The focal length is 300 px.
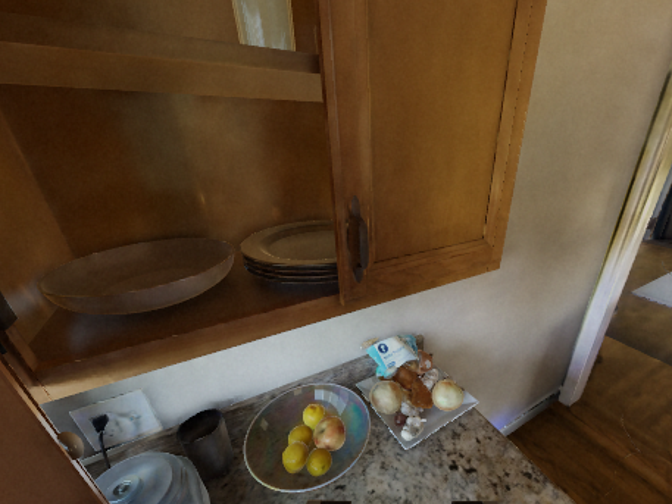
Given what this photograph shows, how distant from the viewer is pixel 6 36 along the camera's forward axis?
0.32m

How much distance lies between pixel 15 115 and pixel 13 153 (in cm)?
5.7

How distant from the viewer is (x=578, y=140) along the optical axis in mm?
1025

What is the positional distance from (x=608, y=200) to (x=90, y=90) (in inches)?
70.21

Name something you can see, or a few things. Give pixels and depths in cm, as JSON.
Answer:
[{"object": "dark cup", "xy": [208, 445], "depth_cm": 68.1}, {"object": "wide bowl", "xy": [115, 272], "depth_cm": 57.8}, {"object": "cabinet door", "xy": [424, 178], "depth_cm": 44.7}, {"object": "plate", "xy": [312, 243], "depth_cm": 60.1}]

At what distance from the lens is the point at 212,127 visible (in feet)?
2.05

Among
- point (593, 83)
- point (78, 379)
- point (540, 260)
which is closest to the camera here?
point (78, 379)

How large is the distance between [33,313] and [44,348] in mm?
69

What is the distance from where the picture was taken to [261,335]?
0.44 m

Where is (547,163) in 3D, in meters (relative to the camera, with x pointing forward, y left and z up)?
(0.998, -0.781, 0.315)

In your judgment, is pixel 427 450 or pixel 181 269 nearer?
pixel 181 269

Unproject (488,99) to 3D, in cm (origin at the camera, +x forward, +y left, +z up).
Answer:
(45.0, -24.1, 23.0)

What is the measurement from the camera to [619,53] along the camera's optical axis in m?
0.98

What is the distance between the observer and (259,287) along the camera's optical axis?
0.51m

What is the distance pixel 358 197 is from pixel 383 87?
13.6 cm

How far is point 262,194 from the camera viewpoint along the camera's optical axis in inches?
27.03

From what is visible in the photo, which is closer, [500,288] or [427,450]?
[427,450]

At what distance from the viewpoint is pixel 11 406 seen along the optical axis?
68 millimetres
